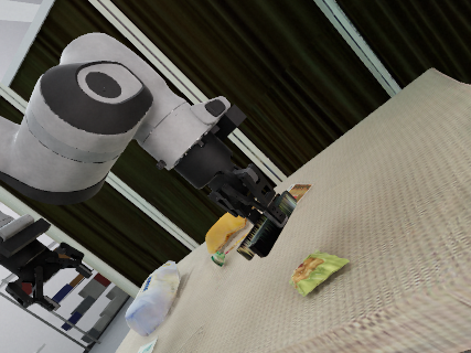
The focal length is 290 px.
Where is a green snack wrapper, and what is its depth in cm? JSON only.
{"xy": [313, 274], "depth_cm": 39.4}
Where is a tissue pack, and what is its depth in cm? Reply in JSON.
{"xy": [149, 298], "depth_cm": 82.2}
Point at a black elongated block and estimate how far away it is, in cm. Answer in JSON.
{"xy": [260, 236], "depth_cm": 40.6}
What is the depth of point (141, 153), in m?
1.28
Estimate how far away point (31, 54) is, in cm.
114.2
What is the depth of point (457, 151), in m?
0.39
